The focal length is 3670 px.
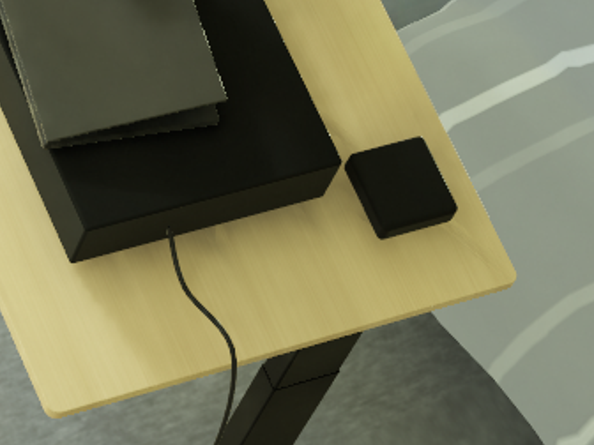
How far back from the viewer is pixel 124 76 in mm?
4455

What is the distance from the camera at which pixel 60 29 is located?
14.686 feet

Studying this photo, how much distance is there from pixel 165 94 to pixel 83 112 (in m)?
0.102

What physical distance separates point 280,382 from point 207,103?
1.620 feet

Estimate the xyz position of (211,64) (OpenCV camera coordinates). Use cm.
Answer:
(-10.5, -19.3, 447.4)

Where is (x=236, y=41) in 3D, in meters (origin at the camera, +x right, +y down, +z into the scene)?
(-0.076, -0.227, 4.581)

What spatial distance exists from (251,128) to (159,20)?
0.176 metres

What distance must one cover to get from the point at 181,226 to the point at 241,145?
0.408ft

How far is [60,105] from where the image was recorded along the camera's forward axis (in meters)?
4.429

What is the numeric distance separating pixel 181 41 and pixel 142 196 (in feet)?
0.666

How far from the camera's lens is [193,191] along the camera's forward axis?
4456 millimetres

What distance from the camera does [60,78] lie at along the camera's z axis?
4.446m

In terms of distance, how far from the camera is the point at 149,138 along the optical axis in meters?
4.475

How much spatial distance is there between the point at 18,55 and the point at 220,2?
0.289 m

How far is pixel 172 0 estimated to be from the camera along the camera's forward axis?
4509mm

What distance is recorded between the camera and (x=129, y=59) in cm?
446.7

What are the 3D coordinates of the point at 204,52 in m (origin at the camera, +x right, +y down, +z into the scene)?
(-0.114, -0.209, 4.481)

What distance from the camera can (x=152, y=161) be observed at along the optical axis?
4.460 m
